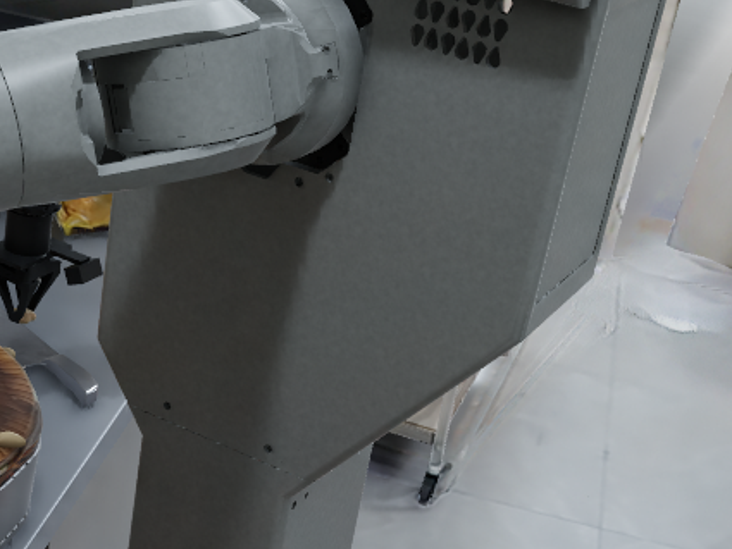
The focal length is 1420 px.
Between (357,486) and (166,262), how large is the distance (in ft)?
1.056

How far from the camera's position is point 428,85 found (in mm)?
1056

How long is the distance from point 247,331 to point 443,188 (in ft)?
0.749

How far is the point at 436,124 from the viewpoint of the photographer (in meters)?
1.062

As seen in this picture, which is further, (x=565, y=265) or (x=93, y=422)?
(x=93, y=422)

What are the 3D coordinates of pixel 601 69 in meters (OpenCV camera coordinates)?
(0.172, -0.149, 1.044)

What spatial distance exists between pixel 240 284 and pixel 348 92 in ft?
0.681

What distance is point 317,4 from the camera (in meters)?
1.044

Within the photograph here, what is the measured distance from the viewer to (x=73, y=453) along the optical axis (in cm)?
168.0

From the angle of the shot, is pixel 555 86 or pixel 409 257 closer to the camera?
pixel 555 86

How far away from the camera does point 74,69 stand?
2.976ft

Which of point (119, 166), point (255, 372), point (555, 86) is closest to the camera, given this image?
point (119, 166)

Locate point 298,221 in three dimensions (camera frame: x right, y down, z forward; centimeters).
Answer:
(-5.4, -4.3, 114.1)

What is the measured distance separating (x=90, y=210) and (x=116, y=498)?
20.40 inches

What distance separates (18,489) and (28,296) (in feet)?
1.238

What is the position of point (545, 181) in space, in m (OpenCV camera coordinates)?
(0.130, -0.067, 1.036)

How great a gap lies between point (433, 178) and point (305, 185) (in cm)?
11.1

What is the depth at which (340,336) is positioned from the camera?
115.4cm

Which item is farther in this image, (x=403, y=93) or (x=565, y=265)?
(x=565, y=265)

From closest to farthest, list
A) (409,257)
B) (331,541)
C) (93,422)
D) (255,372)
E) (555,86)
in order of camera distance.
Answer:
(555,86) < (409,257) < (255,372) < (331,541) < (93,422)

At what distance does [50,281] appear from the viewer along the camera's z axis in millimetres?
1823

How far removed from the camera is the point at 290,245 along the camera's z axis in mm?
1151

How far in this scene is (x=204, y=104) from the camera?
951mm
